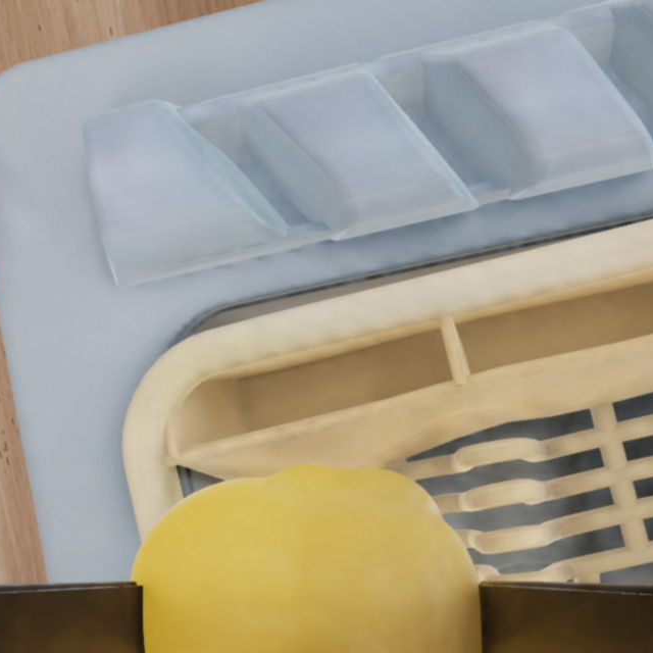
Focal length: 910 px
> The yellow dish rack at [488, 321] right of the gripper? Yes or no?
yes
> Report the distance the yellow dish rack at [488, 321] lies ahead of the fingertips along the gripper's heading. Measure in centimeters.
8.7 cm
